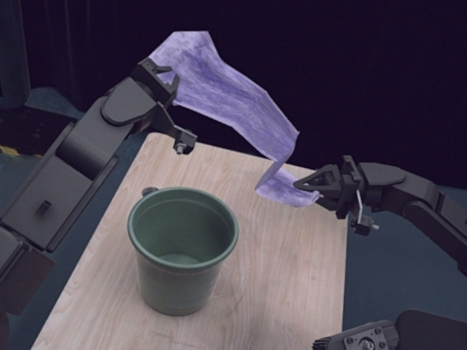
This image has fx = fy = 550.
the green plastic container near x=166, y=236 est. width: 203 millimetres
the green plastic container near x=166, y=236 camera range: 1228 millimetres
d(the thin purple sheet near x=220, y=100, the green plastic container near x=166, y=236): 474 millimetres
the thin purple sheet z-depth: 847 millimetres
